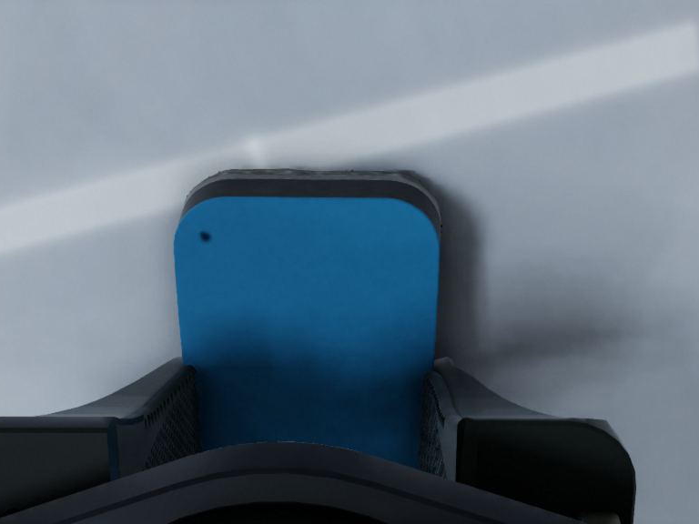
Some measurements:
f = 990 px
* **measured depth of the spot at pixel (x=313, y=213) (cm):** 17.9
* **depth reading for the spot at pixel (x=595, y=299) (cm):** 20.6
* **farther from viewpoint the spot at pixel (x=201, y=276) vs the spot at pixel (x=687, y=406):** spot at pixel (x=687, y=406)
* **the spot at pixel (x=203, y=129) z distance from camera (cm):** 19.5
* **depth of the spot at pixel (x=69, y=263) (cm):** 20.5
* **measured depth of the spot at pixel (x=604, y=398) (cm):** 21.4
